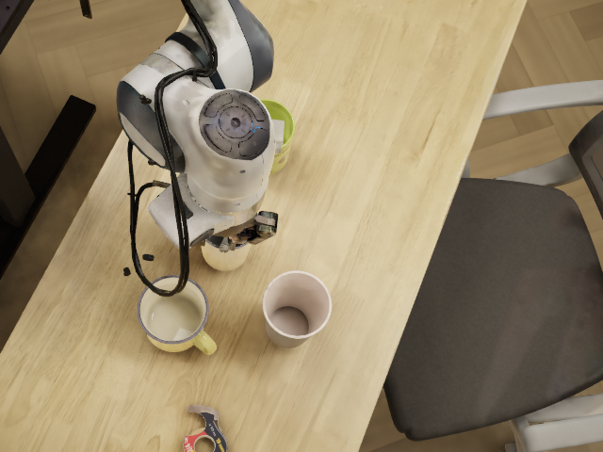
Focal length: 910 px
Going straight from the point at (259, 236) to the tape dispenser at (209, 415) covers 1 foot.
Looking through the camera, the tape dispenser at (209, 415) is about 4 feet away.
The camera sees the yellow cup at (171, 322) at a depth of 4 feet.
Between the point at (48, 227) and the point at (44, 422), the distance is 3 feet.
